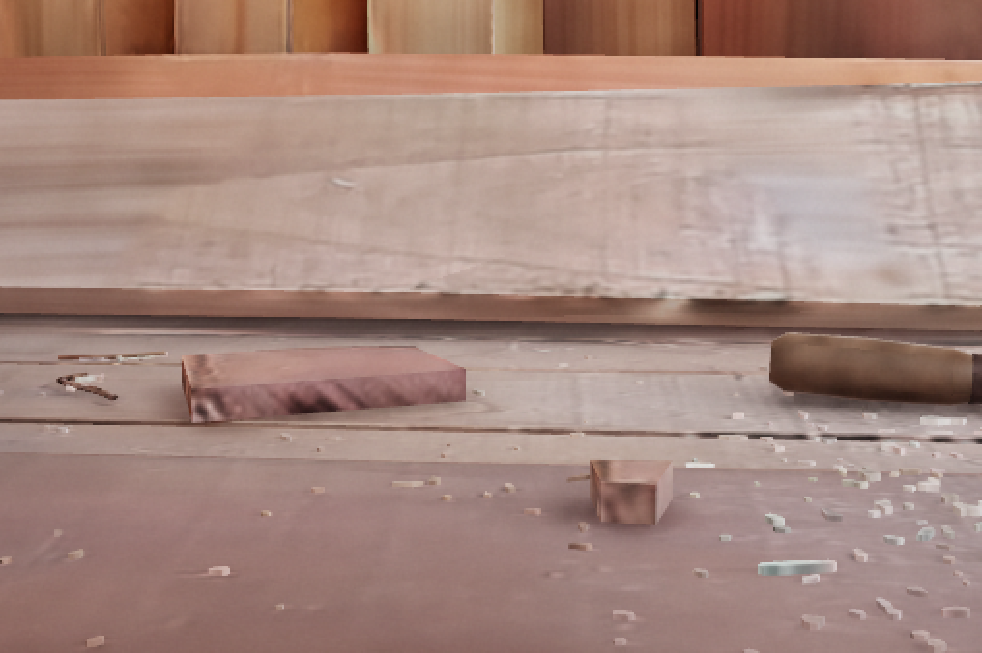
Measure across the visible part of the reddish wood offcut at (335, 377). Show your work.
Real size ≈ 9.6 cm
Opposite edges: (183, 389), (463, 368)
Apparent size = √((463 - 183)² + (389 - 368)²) = 281 px
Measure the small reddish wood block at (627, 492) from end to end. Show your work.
Real size ≈ 2.1 cm
Opposite edges: (590, 492), (672, 492)
Apparent size = 672 - 590 = 82 px
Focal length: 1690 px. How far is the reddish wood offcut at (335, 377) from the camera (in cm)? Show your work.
Distance from the camera = focal length · real size / apparent size = 1690 · 9.6 / 281 = 57.7 cm
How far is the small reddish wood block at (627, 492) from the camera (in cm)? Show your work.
Distance from the camera = focal length · real size / apparent size = 1690 · 2.1 / 82 = 43.3 cm
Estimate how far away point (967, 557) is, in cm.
38.3
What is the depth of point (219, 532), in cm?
40.8
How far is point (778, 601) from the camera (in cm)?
35.5
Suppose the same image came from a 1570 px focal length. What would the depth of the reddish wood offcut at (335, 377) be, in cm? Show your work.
Distance from the camera = focal length · real size / apparent size = 1570 · 9.6 / 281 = 53.6 cm
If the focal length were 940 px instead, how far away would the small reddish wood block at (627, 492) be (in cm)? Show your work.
Distance from the camera = focal length · real size / apparent size = 940 · 2.1 / 82 = 24.1 cm
